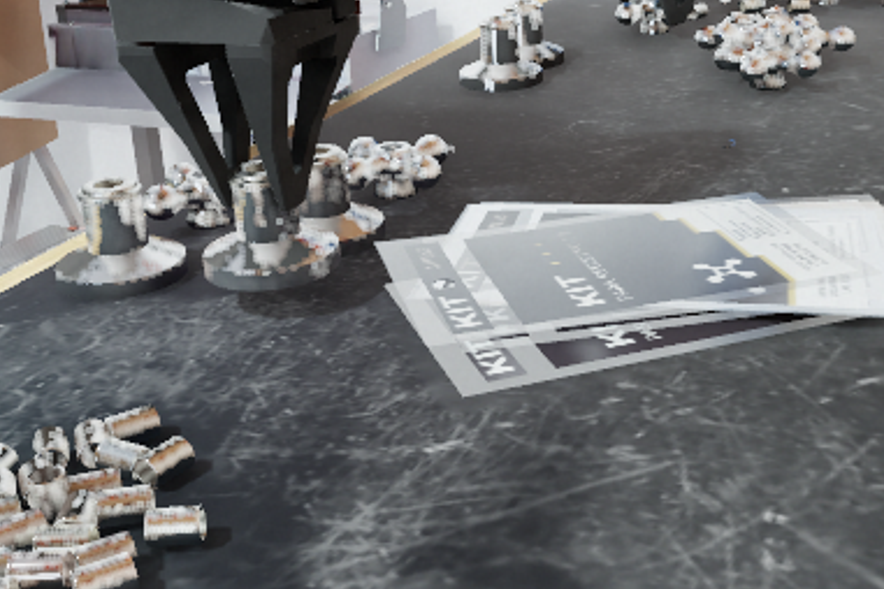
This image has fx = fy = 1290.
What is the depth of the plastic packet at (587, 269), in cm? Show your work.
True size ≈ 18.3 cm
Edges: (401, 294), (825, 238)
Size in pixels = √((825 - 401)² + (294 - 238)²) = 428 px
Depth = focal length × true size / size in pixels = 1290 × 18.3 / 428 = 55.2 cm
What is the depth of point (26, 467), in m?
0.402
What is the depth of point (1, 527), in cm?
37.0
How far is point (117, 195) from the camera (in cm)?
55.0
